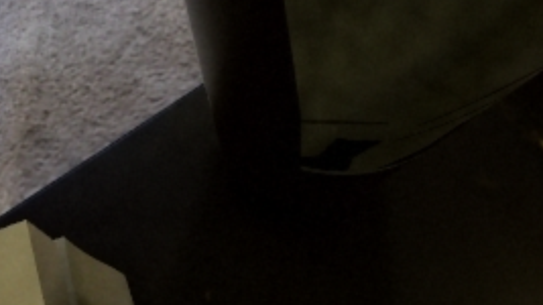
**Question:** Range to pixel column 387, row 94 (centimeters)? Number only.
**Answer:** 7.2

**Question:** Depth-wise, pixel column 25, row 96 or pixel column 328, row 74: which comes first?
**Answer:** pixel column 328, row 74

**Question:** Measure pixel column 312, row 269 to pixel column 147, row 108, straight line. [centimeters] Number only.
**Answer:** 49.6

